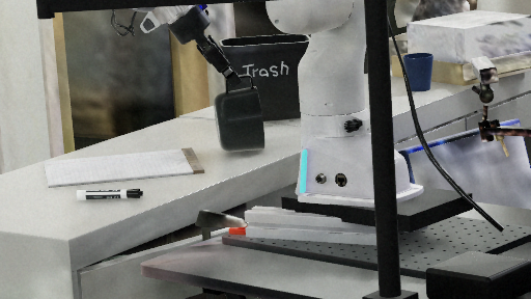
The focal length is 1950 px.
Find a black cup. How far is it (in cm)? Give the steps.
Location: (238, 124)
Edges: (214, 117), (261, 110)
Size in pixels = √((261 - 214)² + (117 - 110)²) = 48 px
True size ≈ 9.3 cm
Distance = focal length · true size / size in pixels = 1950 · 9.3 / 48 = 377.8 cm
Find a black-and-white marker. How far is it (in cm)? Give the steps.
Location: (88, 195)
Edges: (75, 195), (126, 193)
Size in pixels = √((126 - 75)² + (195 - 193)²) = 51 px
True size ≈ 9.4 cm
Distance = focal length · true size / size in pixels = 1950 · 9.4 / 51 = 359.4 cm
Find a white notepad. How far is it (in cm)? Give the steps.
Location: (143, 161)
Edges: (45, 174), (198, 160)
Size in pixels = √((198 - 45)² + (174 - 160)²) = 154 px
True size ≈ 29.8 cm
Distance = focal length · true size / size in pixels = 1950 · 29.8 / 154 = 377.3 cm
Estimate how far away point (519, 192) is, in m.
4.281
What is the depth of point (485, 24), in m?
4.466
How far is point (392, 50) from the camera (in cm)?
475.7
